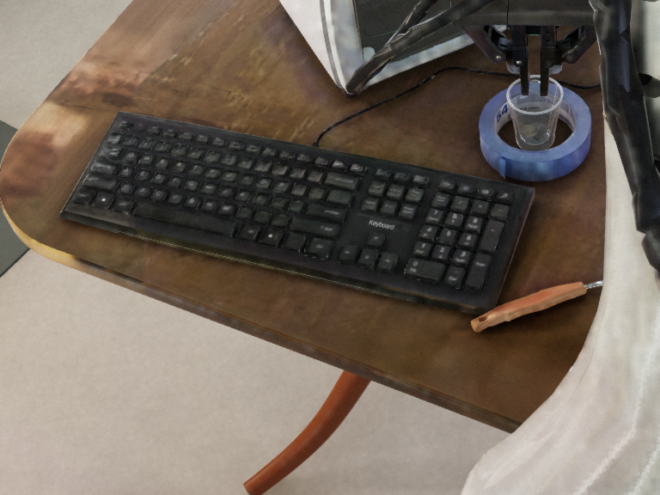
**Question:** Distance of the blue tape roll at <567, 155> from the lens? (in centimetres)
**Answer:** 105.0 centimetres

**Question:** Would the black keyboard at <472, 245> be farther from the viewpoint than the point at <334, 423>? Yes or no?
**Answer:** No

**Question:** Depth estimate for the slotted spatula at <499, 316>, please. (in centimetres)
**Answer:** 96.6 centimetres

**Question:** Which is the more distant of the point at <133, 388> and the point at <404, 25>?
**Answer:** The point at <133, 388>

**Question:** What's the camera depth reading for the point at <120, 259>? (in centimetres)
**Answer:** 108.7 centimetres

**Question:** What is the distance between the camera and the point at <222, 125>? (in centimetres)
**Answer:** 118.5 centimetres

**Question:** What is the depth value of the point at <41, 208>? (in centimetres)
**Answer:** 114.7 centimetres

**Question:** Quick one: depth of the point at <180, 225>? (in centimetres)
**Answer:** 108.8 centimetres

